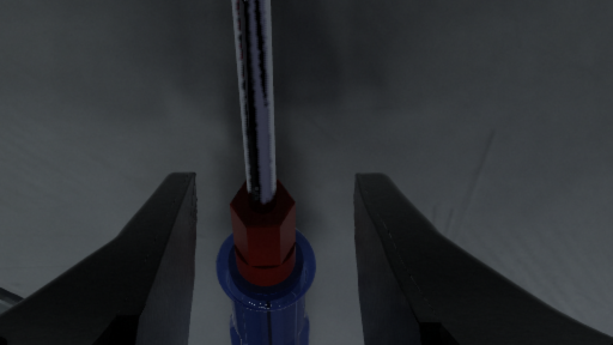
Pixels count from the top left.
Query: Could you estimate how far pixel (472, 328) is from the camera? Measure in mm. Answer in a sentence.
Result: Pixel (472, 328) has a depth from the camera of 84 mm.
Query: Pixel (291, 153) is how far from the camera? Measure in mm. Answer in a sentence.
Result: The scene depth at pixel (291, 153) is 181 mm.
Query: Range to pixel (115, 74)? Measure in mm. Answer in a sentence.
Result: From the lens, pixel (115, 74) is about 159 mm away.
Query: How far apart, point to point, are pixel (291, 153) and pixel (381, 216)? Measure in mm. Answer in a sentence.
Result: Taking depth into account, pixel (291, 153) and pixel (381, 216) are 60 mm apart.
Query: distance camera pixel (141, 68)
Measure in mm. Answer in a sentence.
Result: In camera coordinates, pixel (141, 68) has a depth of 157 mm.
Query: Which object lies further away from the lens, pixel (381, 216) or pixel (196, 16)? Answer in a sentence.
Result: Out of pixel (381, 216) and pixel (196, 16), the one further from the camera is pixel (196, 16).
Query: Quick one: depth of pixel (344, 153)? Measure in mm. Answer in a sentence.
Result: The camera sees pixel (344, 153) at a depth of 181 mm.
